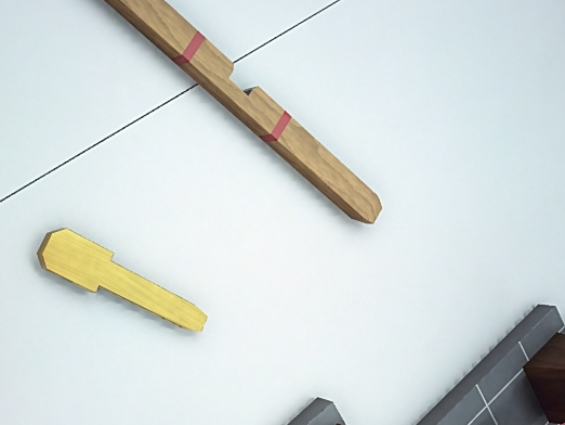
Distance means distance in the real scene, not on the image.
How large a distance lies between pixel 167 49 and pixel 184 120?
0.091ft

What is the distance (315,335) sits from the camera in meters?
0.379

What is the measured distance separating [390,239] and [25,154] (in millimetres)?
165

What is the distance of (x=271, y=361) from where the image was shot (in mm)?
367

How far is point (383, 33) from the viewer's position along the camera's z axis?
39.9 centimetres

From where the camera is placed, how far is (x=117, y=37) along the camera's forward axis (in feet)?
1.092

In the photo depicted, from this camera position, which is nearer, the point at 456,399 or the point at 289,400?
the point at 289,400

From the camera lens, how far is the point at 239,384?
14.15 inches

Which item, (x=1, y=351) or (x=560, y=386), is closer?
(x=1, y=351)

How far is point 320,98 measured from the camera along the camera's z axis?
381 mm

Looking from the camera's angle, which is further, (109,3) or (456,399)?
(456,399)

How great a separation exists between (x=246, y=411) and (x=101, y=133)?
12.4 centimetres

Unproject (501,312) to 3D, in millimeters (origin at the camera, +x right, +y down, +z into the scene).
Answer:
(105, 48, 437)

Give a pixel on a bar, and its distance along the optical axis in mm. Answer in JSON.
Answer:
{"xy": [200, 58], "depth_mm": 339}

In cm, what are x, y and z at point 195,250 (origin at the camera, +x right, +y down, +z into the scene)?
(-3.4, 1.5, 34.9)

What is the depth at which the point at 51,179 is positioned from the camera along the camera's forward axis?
0.319m

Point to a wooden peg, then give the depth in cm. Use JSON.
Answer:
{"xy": [73, 250], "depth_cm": 31.6}

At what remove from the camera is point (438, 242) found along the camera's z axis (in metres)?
0.416

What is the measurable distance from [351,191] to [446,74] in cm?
8.2
